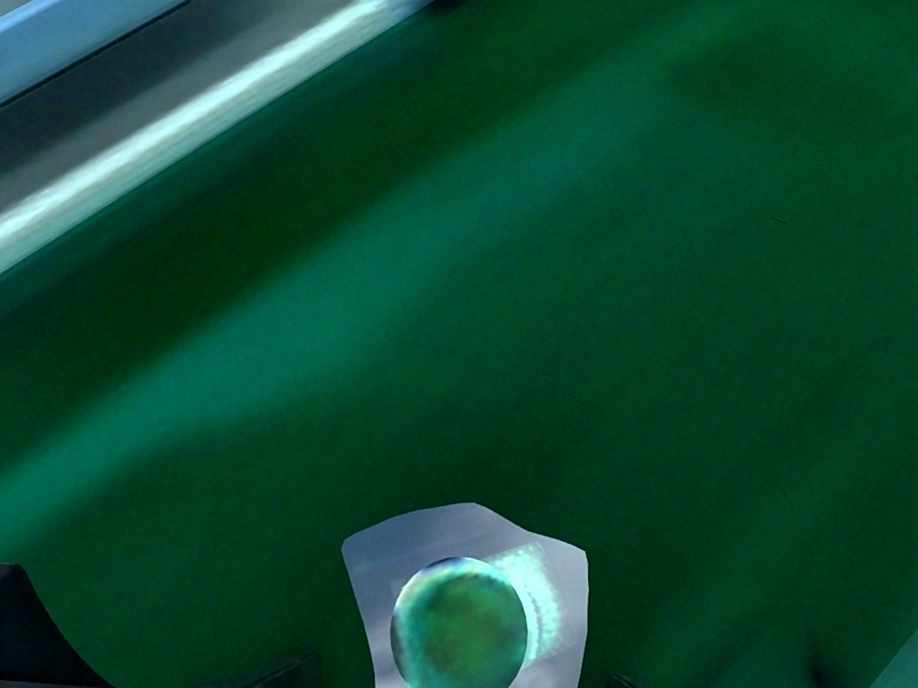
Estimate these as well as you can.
Wrist-cam up/down from the gripper axis toward the surface at column 694, row 441 = up
required fingertip move to reach the surface at column 765, row 496 (centimetres; use signs: + is right and down and forward) = +9, -3, +5
shift to point the fingers at the surface at column 446, row 398 (centimetres; use signs: + is right and down) = -1, -5
side shift to align with the surface at column 694, row 441 (centimetres; positive means right) = +7
the surface at column 446, row 398 approach depth from the jaw tips (centimetres) = 6
the surface at column 694, row 441 distance from lens (centimetres) = 18
